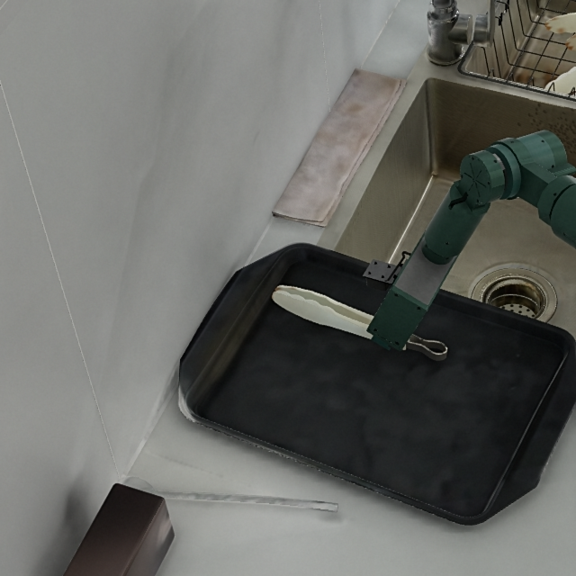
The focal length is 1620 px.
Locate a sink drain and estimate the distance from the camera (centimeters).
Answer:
(482,294), 212.9 centimeters

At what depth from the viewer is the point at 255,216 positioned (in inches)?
76.59

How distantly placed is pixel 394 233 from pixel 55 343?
0.742 metres

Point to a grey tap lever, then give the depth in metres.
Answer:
[484, 26], 2.102 metres

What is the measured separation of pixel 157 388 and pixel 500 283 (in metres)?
0.559

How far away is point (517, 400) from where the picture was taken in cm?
178.1

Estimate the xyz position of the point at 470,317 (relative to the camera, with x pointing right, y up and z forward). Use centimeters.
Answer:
(21.0, -3.4, 186.1)

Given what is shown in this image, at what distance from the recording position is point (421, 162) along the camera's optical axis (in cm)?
221.1

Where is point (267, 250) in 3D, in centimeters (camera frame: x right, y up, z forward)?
(-2.5, 4.5, 196.8)

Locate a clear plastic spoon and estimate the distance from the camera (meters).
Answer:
(231, 498), 1.732 meters

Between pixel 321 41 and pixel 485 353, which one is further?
pixel 321 41

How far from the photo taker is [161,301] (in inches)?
68.82

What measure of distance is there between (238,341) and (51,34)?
58.0 centimetres

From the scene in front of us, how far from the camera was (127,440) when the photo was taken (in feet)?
5.767

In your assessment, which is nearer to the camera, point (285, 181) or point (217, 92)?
point (217, 92)

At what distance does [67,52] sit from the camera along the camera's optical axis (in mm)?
1418

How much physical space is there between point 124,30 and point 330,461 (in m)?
0.534

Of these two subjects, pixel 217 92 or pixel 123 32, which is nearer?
pixel 123 32

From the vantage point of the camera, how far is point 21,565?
159.2 cm

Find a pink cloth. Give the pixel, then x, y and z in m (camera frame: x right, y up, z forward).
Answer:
[369, 103], at (0.106, 0.240, 2.109)

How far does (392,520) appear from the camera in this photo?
67.02 inches
